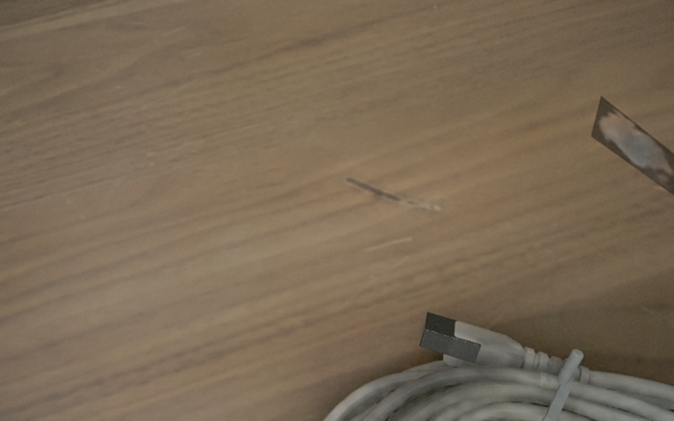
how much farther is point (274, 322) compared to point (530, 405) -> By about 0.034 meters.
how much farther is point (217, 11) compared to point (176, 263) -> By about 0.047 meters.
Find the distance between point (64, 197) and the camera. -> Close to 0.248 meters.
Estimate depth: point (198, 30). -> I'd say 0.282 meters.
What distance separates point (186, 37) from the camera? -> The camera is 0.280 meters from point (186, 37).
How far is point (176, 263) from point (530, 405)? -> Roughly 0.131 meters.
